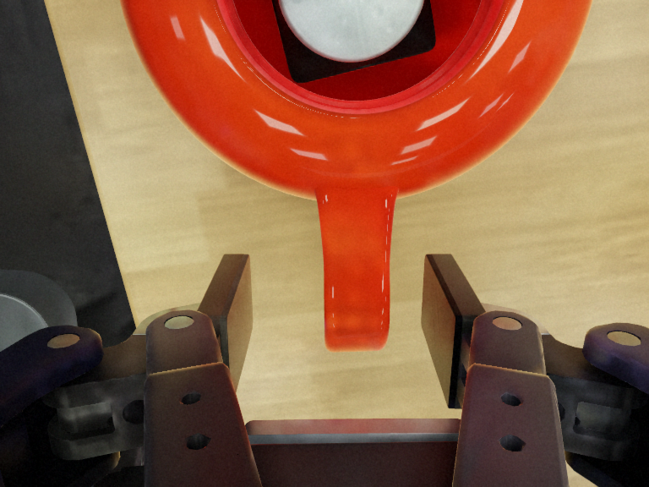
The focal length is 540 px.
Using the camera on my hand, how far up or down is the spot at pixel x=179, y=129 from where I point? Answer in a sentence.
Measured in the wrist cam image, the spot at pixel x=179, y=129's vertical distance from the end effector's aim line is 3 centimetres up.
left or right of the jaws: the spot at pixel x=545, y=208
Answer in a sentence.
For alignment with the spot at pixel x=545, y=208, the direction of travel is right.
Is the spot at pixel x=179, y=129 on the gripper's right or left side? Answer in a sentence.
Aligning the TCP with the spot at pixel x=179, y=129 requires a shift to the left.
